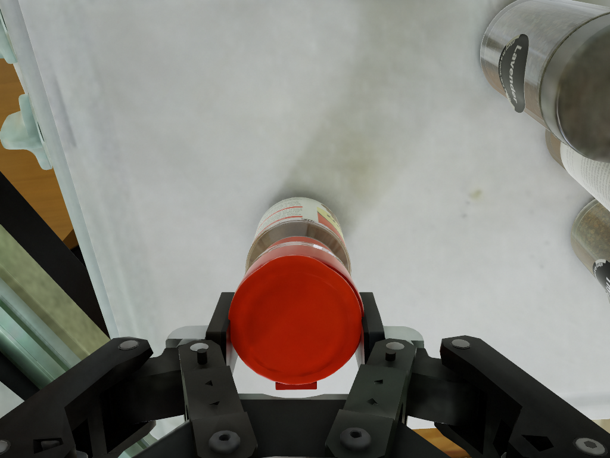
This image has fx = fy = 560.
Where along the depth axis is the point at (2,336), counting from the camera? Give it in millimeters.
426 mm

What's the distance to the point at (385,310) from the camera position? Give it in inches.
12.3 in

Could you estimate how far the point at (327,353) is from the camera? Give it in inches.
7.2 in

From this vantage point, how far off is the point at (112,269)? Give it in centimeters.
30.6 cm

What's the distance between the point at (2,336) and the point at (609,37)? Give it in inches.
17.2 in

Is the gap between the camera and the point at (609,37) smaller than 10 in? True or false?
True

